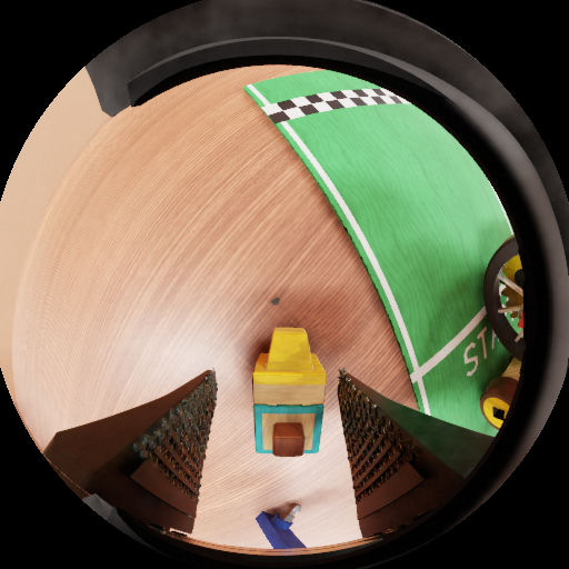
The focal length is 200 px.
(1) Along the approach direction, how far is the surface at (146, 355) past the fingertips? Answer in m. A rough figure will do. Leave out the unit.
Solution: 0.02
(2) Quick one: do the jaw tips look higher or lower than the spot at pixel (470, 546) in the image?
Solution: higher
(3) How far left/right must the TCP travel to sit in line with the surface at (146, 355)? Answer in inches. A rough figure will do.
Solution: left by 4
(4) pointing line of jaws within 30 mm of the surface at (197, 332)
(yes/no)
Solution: no
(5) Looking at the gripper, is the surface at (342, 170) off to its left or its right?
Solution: right
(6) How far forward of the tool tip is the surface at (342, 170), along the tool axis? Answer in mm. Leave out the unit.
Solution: 54
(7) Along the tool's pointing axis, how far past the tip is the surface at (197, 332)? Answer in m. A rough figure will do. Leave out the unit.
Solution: 0.03
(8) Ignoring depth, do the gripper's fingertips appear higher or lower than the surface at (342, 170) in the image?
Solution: lower
